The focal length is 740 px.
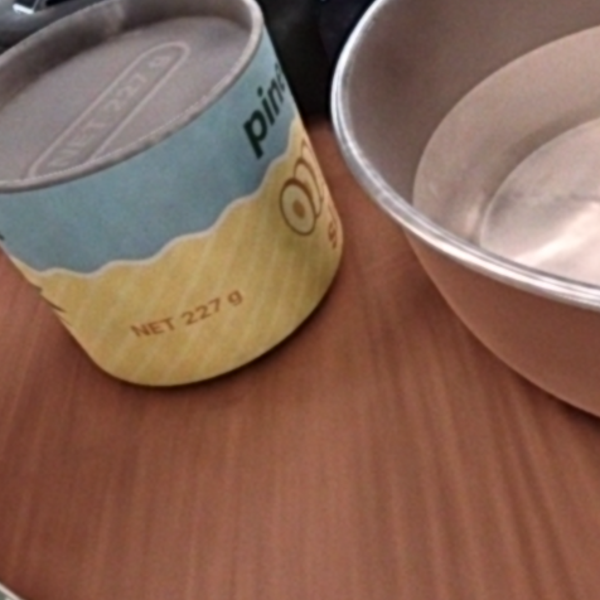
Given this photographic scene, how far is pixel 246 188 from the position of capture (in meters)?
0.131

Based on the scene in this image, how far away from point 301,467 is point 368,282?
0.042 meters

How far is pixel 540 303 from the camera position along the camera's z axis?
0.091m

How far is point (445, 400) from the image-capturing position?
13.5cm

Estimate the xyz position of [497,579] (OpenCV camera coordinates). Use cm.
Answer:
(2.9, 4.0, 11.4)

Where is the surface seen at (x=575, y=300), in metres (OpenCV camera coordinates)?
(0.030, 0.000, 0.080)

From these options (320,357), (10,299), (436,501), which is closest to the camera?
(436,501)

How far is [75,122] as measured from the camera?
0.465 ft

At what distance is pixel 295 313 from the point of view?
0.505 feet

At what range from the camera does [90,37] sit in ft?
0.534

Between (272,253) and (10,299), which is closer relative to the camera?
(272,253)

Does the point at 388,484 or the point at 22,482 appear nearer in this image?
the point at 388,484

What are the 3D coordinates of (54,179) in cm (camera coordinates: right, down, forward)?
(-3.8, -1.9, 11.6)

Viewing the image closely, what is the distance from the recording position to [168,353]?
0.149 metres

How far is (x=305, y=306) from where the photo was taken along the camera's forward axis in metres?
0.155

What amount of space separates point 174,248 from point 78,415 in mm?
51

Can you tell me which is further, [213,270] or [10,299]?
[10,299]

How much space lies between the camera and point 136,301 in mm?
137

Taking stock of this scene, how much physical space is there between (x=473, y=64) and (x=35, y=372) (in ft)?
0.391

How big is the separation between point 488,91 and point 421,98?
0.023 m

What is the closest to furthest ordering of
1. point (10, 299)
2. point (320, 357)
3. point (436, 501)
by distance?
point (436, 501)
point (320, 357)
point (10, 299)

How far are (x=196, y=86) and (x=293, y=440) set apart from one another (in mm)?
68

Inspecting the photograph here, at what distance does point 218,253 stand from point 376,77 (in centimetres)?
4.3
